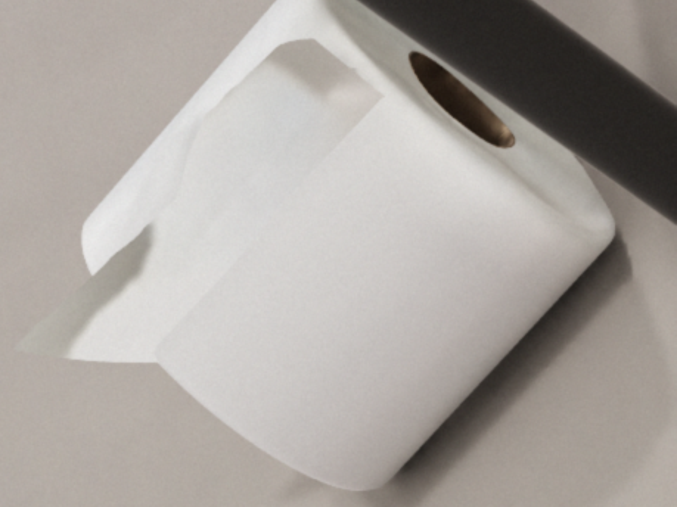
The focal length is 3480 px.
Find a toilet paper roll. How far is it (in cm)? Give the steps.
Location: (334, 277)
Edges: (159, 135), (464, 399)
Size in pixels = √((464 − 159)² + (399 − 135)²) = 403 px
True size ≈ 11.4 cm
Distance = focal length × true size ÷ size in pixels = 3480 × 11.4 ÷ 403 = 98.4 cm
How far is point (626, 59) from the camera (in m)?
1.036
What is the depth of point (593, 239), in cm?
96.9
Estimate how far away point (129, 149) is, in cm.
126.0
